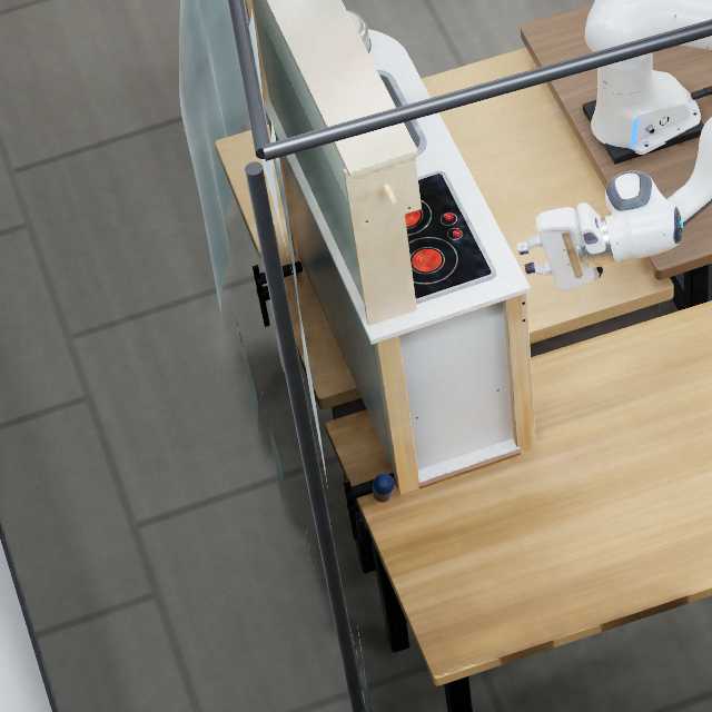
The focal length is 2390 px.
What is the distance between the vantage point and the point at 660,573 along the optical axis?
4.353 m

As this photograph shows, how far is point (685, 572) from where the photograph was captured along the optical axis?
14.267 ft

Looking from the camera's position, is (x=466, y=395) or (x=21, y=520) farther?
(x=21, y=520)

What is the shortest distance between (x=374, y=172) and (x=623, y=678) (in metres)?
1.625

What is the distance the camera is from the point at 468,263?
166.54 inches

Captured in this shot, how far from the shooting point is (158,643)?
5.231 metres

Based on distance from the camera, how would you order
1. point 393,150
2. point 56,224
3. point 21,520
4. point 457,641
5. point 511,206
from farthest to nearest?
point 56,224 → point 21,520 → point 511,206 → point 457,641 → point 393,150

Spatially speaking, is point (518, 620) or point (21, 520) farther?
point (21, 520)

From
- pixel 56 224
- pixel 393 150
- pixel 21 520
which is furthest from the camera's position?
pixel 56 224

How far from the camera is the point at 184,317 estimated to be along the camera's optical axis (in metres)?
5.808

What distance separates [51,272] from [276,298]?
2.761 metres

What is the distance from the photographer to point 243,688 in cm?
513.9

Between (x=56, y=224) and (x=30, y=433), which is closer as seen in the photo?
(x=30, y=433)

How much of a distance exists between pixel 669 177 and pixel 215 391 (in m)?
1.335

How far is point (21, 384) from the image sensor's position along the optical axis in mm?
5728

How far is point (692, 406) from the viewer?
458.0 cm

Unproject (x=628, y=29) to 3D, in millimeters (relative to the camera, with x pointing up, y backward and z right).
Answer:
(627, -4591, 522)

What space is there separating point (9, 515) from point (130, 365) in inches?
19.39

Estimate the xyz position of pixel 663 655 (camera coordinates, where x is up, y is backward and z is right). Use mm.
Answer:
(-638, -5086, 655)

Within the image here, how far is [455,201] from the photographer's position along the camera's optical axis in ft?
14.187

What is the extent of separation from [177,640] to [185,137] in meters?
1.527

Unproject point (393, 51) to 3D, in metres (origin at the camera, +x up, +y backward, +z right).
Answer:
(0.584, -4.588, 0.072)

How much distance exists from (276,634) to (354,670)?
1.204 m
